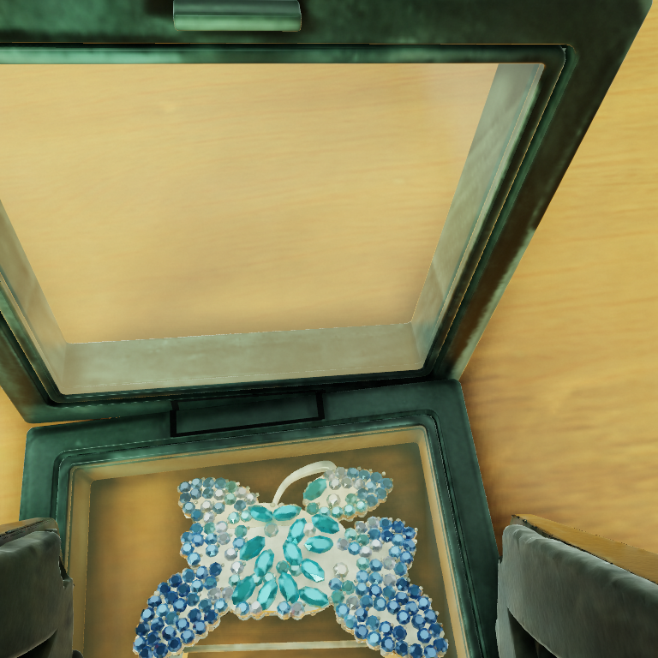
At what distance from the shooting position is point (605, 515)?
0.10 m

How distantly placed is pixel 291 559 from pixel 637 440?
62 millimetres

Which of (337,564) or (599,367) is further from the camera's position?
(599,367)

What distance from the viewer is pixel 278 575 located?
0.296 ft

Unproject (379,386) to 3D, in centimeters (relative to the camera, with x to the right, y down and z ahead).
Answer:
(0.8, 0.9, 10.4)

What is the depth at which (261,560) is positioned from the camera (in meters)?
0.09

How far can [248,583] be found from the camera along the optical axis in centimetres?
8.8

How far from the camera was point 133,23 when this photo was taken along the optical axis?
0.05 metres

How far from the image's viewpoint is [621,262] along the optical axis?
0.13 meters

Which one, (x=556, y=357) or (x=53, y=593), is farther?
(x=556, y=357)

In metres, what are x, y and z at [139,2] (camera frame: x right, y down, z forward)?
(-0.014, -0.024, 0.048)

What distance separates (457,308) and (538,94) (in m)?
0.03

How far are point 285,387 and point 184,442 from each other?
1.8 centimetres

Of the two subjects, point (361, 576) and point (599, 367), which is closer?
point (361, 576)

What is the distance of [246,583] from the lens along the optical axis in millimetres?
88

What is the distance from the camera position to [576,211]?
0.13 metres

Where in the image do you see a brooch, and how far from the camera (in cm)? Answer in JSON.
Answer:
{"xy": [380, 559], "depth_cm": 9.1}

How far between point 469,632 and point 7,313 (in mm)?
72
